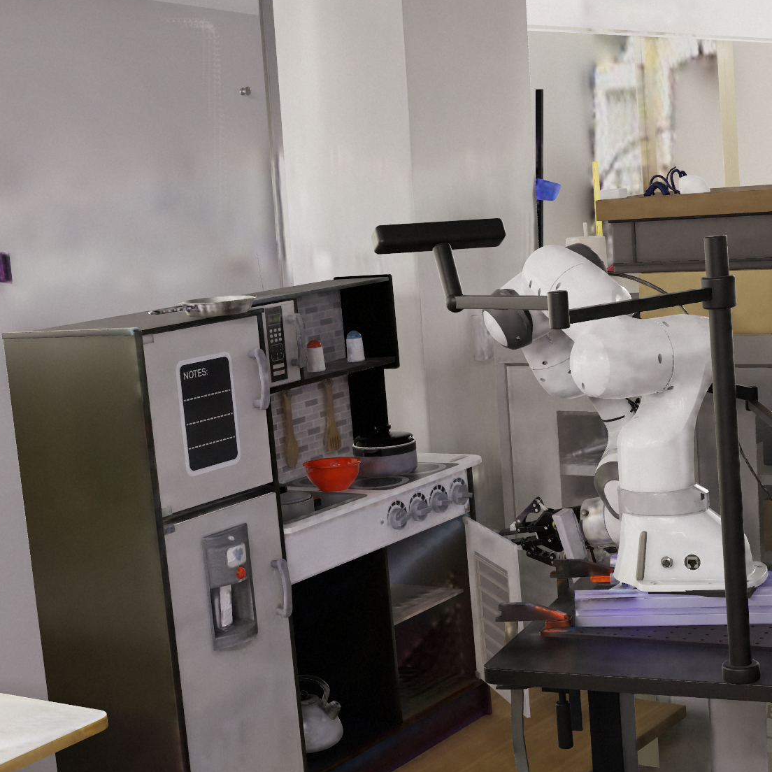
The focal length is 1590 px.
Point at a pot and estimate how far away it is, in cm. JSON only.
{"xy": [377, 461], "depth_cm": 300.2}
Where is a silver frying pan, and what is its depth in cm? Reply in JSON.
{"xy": [199, 310], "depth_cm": 247.1}
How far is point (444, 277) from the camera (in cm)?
201.5
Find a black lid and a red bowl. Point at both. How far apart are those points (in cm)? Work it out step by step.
Black lid: at (368, 440), depth ≈ 301.4 cm
Red bowl: at (330, 472), depth ≈ 288.4 cm
Offset across the image ≈ 9.3 cm
Depth offset = 301.4 - 288.4 = 13.0 cm
Total distance = √(offset across the image² + depth offset²) = √(9.3² + 13.0²) = 16.0 cm
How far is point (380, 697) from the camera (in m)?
2.95
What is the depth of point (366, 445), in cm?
301.0
